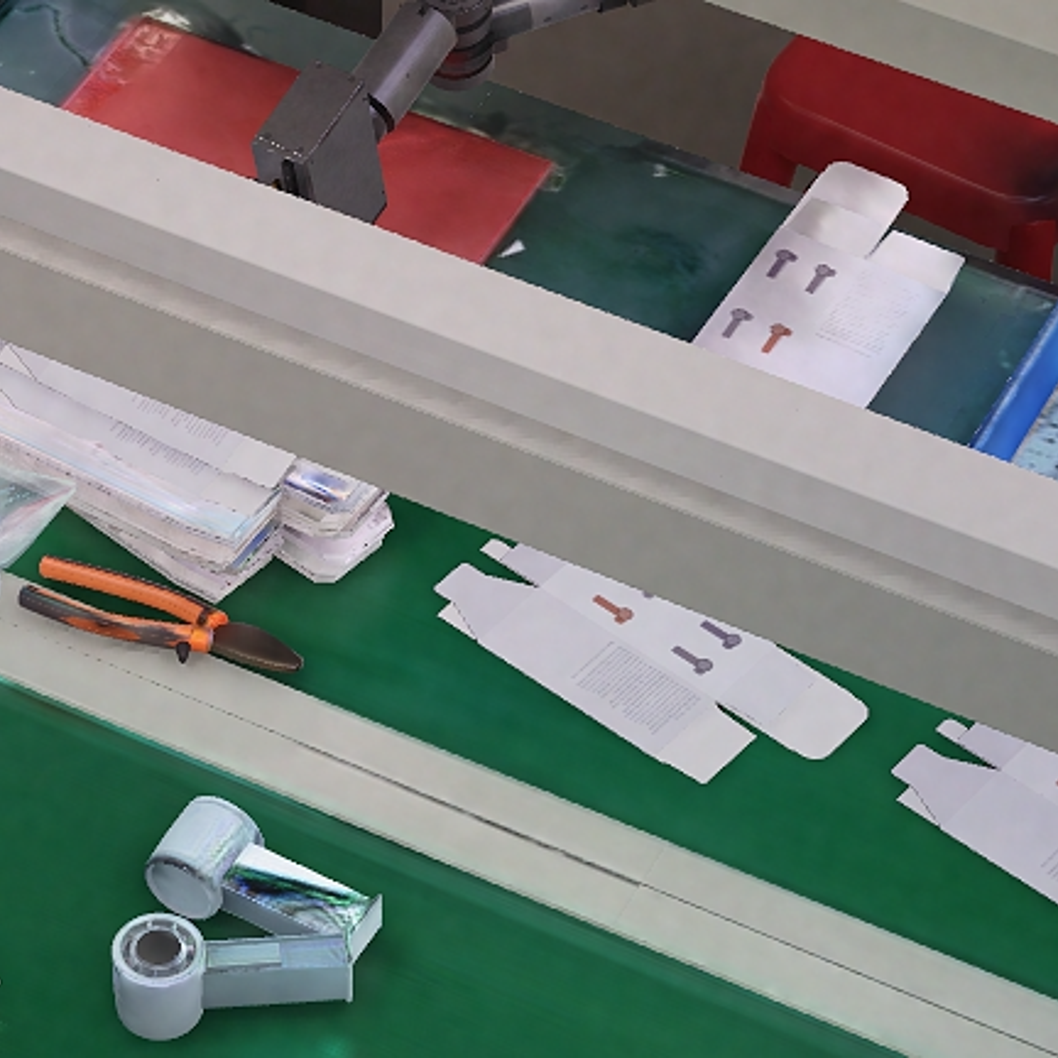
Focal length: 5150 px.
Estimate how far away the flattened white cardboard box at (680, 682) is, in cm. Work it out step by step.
Real size ~ 29.4 cm
Opposite edges: (459, 565), (822, 758)
Apparent size = sqrt((822 - 459)**2 + (758 - 565)**2) = 411 px
Depth = focal length * real size / apparent size = 5150 * 29.4 / 411 = 368.4 cm
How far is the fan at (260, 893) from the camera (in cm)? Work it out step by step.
Real size ~ 14.9 cm
Opposite edges: (165, 835), (359, 953)
Apparent size = sqrt((359 - 165)**2 + (953 - 835)**2) = 227 px
Depth = focal length * real size / apparent size = 5150 * 14.9 / 227 = 338.0 cm
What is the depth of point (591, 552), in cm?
210.5
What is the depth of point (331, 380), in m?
2.114
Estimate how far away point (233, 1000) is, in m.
3.291
